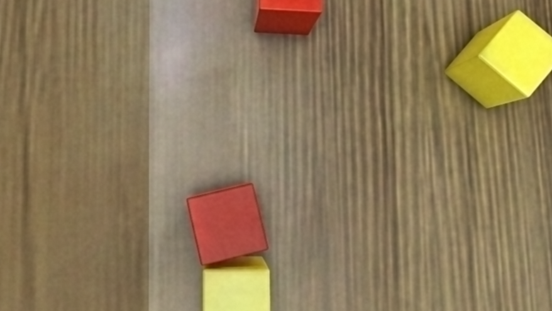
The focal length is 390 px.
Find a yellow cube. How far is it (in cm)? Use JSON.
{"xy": [517, 53], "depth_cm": 17.1}
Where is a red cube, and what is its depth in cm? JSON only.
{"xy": [243, 233], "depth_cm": 16.3}
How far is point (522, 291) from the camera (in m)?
0.19
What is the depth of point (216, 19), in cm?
20.0
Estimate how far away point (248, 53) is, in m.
0.20
